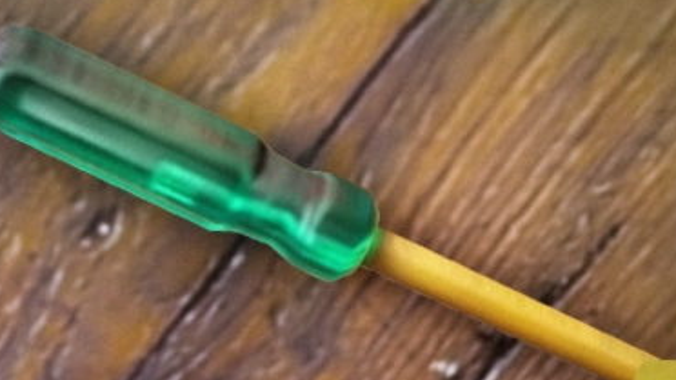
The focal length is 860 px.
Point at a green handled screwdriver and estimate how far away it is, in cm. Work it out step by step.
Position in the image: (251, 200)
Opposite edges: (289, 262), (330, 172)
Size in pixels = √((330 - 289)² + (262 - 172)²) = 99 px
Physical size ≈ 1.7 cm
Distance = focal length × physical size / size in pixels = 860 × 1.7 / 99 = 14.8 cm
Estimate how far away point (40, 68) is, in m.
0.138
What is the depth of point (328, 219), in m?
0.140
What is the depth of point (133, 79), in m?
0.144
